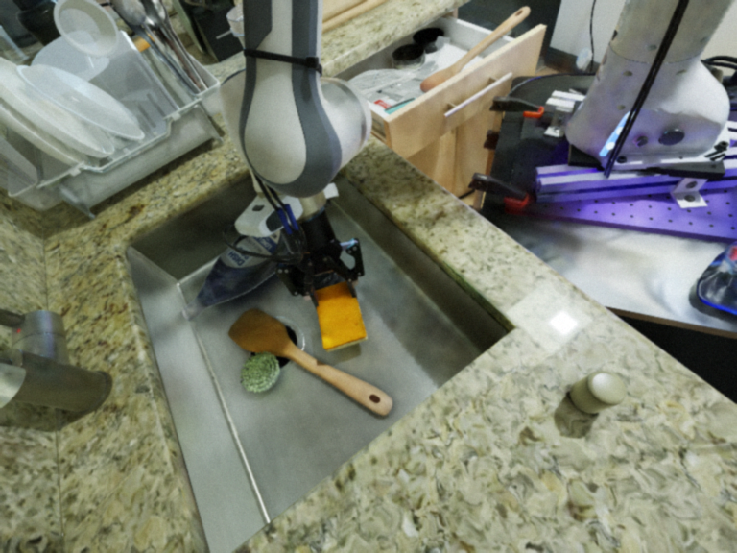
How far off is the metal utensil at <139, 31> from whoever took this picture? Measure in mm. Digits only.
584

distance from camera to the orange sponge at <344, 320>? Measure in mm. Digits only.
529

What depth does the camera see the point at <203, 528> at? Measure in mm. Digits only.
333

